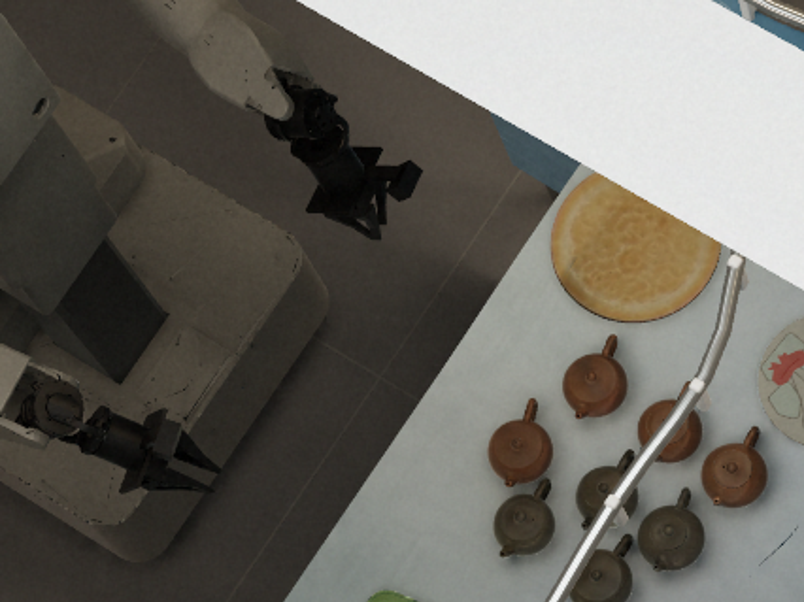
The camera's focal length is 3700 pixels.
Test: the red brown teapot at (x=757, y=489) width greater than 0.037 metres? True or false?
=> true
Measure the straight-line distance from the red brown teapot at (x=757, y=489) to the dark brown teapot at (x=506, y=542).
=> about 0.31 metres
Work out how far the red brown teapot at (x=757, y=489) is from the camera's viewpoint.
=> about 4.47 metres
